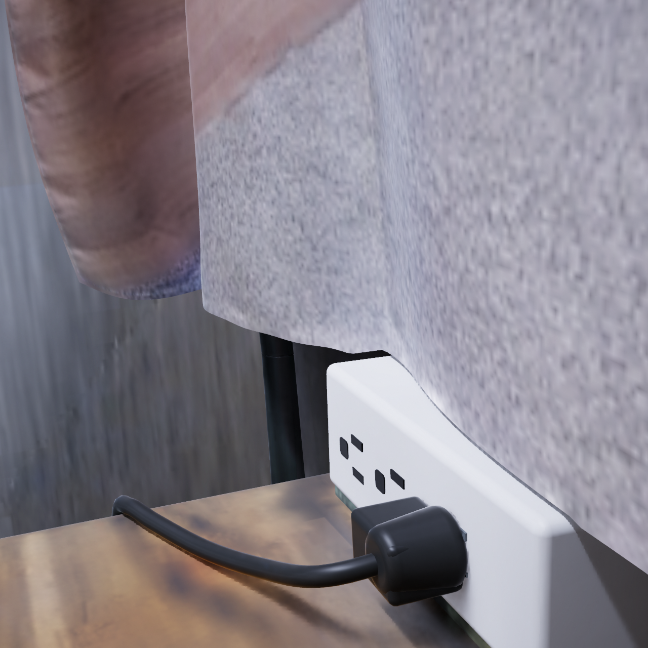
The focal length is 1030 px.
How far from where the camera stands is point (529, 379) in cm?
23.7

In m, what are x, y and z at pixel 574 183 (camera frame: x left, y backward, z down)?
(-0.051, -0.211, -0.029)

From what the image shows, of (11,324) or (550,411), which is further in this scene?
(11,324)

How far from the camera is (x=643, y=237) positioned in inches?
7.52

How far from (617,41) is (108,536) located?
23.2 cm

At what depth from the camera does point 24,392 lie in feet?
4.874

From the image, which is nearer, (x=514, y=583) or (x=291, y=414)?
(x=514, y=583)

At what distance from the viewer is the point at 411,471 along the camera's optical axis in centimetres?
29.2

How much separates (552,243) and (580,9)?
0.048 meters

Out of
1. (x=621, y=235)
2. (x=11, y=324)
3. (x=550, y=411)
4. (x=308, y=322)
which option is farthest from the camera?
(x=11, y=324)

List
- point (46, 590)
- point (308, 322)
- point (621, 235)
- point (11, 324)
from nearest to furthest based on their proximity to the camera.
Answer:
point (621, 235) → point (46, 590) → point (308, 322) → point (11, 324)

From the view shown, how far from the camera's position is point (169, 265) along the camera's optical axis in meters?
0.630

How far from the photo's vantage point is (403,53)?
0.280m

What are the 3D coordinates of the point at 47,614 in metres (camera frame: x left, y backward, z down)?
(0.080, -0.297, 0.084)

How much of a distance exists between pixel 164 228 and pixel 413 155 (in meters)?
0.353

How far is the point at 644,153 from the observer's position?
189 millimetres

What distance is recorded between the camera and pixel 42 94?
57.2 centimetres

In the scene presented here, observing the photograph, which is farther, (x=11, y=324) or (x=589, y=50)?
(x=11, y=324)

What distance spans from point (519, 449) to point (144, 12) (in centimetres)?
40.2

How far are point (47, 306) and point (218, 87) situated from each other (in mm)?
1091

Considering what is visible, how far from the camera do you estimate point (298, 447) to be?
21.77 inches

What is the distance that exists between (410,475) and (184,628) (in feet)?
0.248

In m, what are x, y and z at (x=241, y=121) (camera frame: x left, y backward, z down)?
(0.034, -0.423, -0.083)
